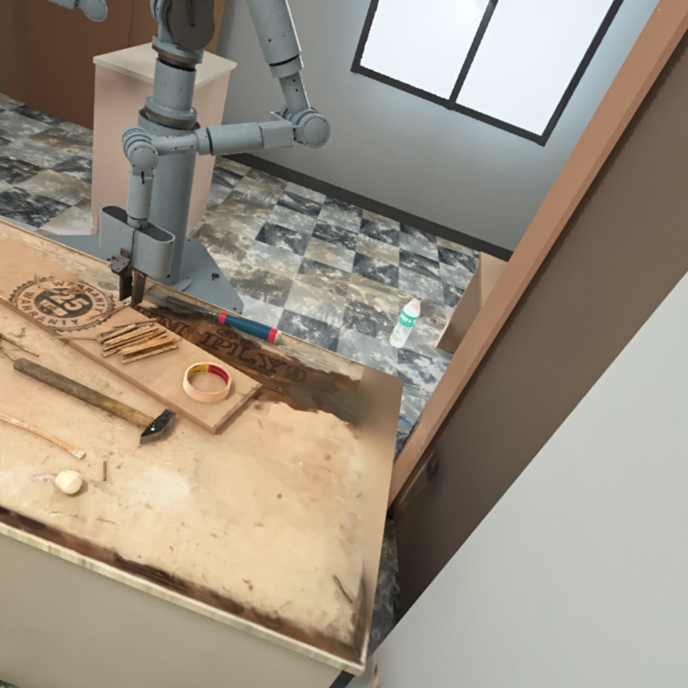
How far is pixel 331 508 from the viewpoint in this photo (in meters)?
0.879

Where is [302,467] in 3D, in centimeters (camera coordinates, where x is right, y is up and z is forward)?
(-7.5, -22.5, 92.8)

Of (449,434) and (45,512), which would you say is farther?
(449,434)

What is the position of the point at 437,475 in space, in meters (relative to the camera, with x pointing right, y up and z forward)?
(0.261, -0.365, 1.417)

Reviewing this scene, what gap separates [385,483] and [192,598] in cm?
39.8

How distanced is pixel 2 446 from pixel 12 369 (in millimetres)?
171

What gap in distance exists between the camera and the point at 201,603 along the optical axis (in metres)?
0.692

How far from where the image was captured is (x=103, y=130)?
1.942 m

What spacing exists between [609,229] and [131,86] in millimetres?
1705

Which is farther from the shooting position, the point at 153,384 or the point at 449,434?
the point at 449,434

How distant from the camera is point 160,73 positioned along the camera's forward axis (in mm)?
1276

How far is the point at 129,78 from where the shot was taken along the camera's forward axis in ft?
6.004

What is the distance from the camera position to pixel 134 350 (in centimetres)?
97.9

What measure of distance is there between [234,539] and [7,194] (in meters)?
2.382

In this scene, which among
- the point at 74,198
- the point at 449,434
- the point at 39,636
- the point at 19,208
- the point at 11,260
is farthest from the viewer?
the point at 74,198

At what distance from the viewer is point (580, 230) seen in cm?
105.7

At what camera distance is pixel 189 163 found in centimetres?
142.0
